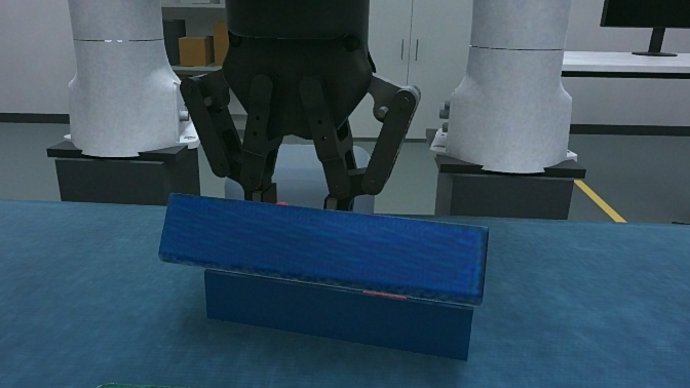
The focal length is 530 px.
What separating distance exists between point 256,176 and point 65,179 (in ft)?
1.583

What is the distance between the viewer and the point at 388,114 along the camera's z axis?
274 mm

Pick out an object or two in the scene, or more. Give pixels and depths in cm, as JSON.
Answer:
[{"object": "long blue box", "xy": [294, 250], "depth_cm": 25.4}]

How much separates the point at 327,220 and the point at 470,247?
0.067 meters

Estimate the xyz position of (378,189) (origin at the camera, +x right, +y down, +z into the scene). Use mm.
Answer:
(18, -2, 288)

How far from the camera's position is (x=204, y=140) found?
304 mm

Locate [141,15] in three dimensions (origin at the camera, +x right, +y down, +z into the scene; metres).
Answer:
(-0.247, -0.216, 0.640)

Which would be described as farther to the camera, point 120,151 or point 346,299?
point 120,151

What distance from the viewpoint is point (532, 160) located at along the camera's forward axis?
2.098ft

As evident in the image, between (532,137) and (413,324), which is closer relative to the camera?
(413,324)

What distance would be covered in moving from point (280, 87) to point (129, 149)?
448 millimetres

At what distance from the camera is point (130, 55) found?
64.4 centimetres

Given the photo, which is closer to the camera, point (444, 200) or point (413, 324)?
point (413, 324)

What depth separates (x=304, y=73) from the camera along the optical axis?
27.9 centimetres

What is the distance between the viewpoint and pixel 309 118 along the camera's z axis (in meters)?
0.280

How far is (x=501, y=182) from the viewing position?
64.3cm

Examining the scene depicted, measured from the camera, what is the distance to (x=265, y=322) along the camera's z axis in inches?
12.63

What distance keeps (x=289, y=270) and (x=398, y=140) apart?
88 millimetres
